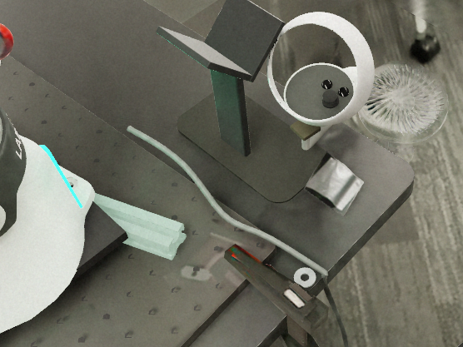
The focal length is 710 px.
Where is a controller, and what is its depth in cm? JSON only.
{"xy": [350, 91], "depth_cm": 65.0}
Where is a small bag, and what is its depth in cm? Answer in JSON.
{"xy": [326, 182], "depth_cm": 67.6}
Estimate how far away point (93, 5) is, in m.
0.849
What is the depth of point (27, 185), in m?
0.513
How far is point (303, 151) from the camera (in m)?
0.703
